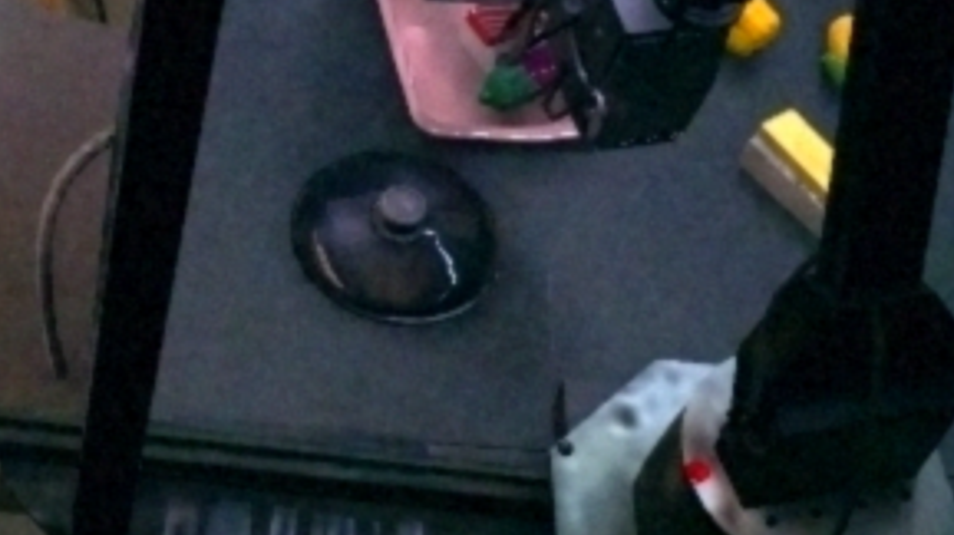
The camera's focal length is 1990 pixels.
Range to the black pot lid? 42.5 inches
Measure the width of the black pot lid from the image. 4.6 inches
